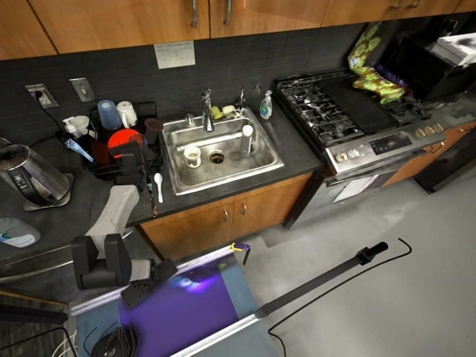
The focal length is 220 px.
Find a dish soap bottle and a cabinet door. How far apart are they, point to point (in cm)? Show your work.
Dish soap bottle: pixel (10, 227), depth ≈ 71.7 cm
Cabinet door: pixel (219, 221), depth ≈ 128.3 cm
Gap across the image ≈ 63.3 cm
Depth gap = 128.3 − 71.7 = 56.6 cm
Distance = √(gap across the image² + depth gap²) = √(63.3² + 56.6²) = 84.9 cm
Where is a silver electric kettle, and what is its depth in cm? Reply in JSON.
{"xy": [21, 175], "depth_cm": 73.1}
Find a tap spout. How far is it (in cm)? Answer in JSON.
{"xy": [208, 125], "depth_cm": 97.1}
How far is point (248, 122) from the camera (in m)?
1.316
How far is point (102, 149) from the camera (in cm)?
96.0
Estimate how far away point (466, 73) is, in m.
1.252
